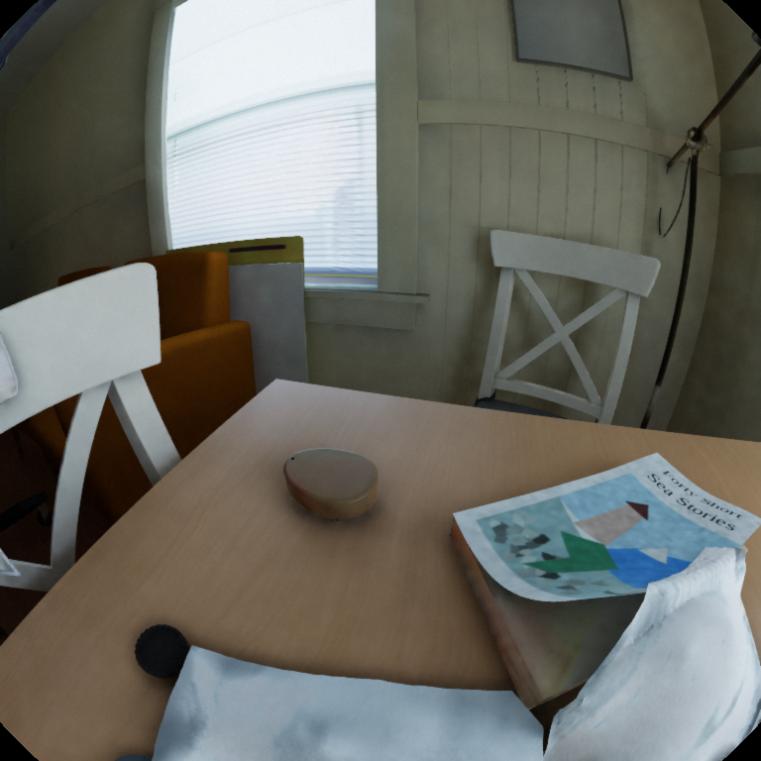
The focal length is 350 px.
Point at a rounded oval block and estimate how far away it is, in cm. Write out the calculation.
Location: (311, 485)
Edges: (286, 484), (378, 484)
Size in pixels = 378 - 286 = 92 px
True size ≈ 6.2 cm
Distance = focal length × true size / size in pixels = 350 × 6.2 / 92 = 23.6 cm
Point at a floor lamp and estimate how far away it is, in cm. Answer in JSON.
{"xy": [694, 137], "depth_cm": 42.1}
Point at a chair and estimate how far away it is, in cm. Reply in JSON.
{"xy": [79, 351], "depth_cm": 22.0}
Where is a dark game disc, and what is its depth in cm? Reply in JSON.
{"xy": [163, 661], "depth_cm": 11.6}
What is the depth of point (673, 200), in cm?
63.7
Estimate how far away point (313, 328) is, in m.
1.142
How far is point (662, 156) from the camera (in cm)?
59.2
